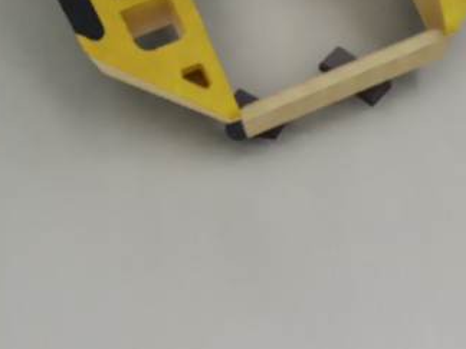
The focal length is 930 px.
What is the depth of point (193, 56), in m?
0.202
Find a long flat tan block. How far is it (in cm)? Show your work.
Location: (378, 65)
Opposite edges: (242, 123), (448, 37)
Apparent size = √((448 − 242)² + (123 − 37)²) = 223 px
Physical size ≈ 5.2 cm
Distance from the camera = focal length × physical size ÷ apparent size = 930 × 5.2 ÷ 223 = 21.7 cm
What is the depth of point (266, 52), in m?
0.247
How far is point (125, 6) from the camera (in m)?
0.194
